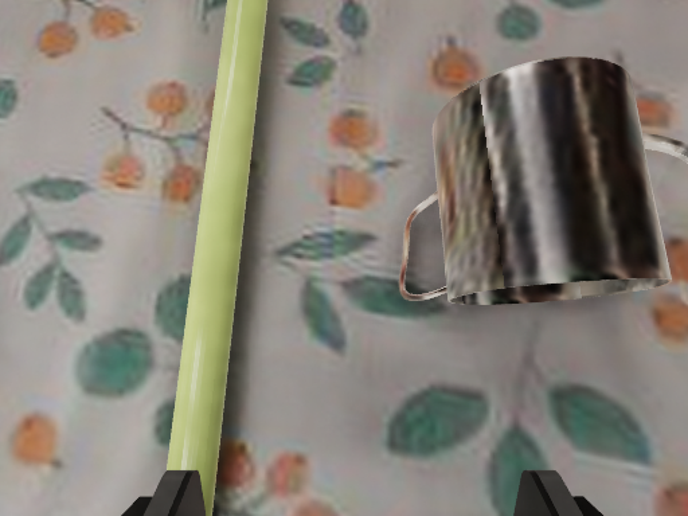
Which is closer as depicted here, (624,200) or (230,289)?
(624,200)

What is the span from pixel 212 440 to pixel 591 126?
0.174 meters

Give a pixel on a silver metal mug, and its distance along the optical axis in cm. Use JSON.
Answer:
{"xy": [567, 137], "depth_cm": 13.2}

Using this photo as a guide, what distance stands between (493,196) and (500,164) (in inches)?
0.42

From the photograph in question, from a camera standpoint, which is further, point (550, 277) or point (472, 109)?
point (472, 109)

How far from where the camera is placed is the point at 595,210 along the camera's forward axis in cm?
12.7

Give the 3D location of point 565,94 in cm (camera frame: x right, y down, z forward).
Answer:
(7.0, -5.1, 13.5)

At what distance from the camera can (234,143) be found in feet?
0.620

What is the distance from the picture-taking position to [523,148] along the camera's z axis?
13.6 cm

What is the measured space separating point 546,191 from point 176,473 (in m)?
0.127

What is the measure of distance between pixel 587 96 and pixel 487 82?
0.031 metres

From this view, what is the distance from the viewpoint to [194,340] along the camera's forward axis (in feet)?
0.564

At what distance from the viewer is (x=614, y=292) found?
17.3 centimetres

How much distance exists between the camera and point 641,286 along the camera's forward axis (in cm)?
16.1

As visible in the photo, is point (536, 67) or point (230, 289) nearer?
point (536, 67)

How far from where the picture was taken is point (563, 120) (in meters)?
0.133

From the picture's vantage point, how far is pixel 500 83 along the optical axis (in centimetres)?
14.3

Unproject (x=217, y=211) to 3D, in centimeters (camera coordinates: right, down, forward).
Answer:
(-5.4, -2.0, 18.2)
